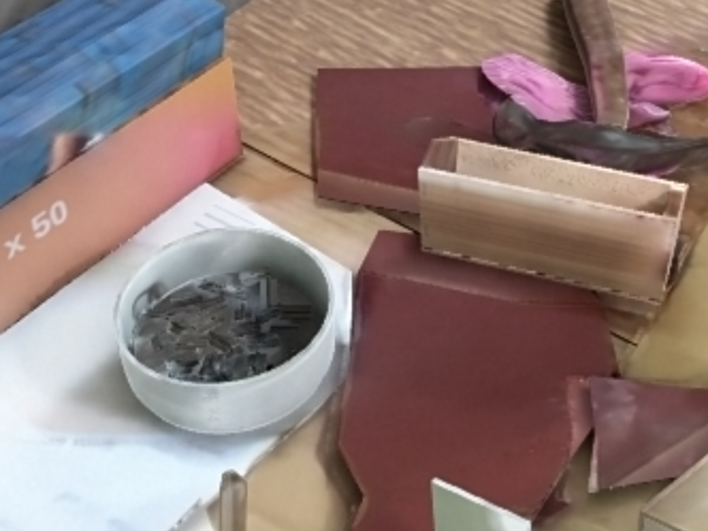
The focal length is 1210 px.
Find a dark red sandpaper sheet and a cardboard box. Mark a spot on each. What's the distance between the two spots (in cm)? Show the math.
Dark red sandpaper sheet: at (515, 395), depth ~ 54.0 cm
Cardboard box: at (39, 192), depth ~ 54.9 cm
Offset across the image ~ 23.4 cm
Depth offset = 54.9 - 54.0 = 0.9 cm
Straight-line distance = sqrt(offset across the image**2 + depth offset**2) = sqrt(23.4**2 + 0.9**2) = 23.4 cm
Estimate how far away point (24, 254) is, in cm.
55.8
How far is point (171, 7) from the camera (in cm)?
58.7
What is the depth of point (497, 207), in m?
0.568
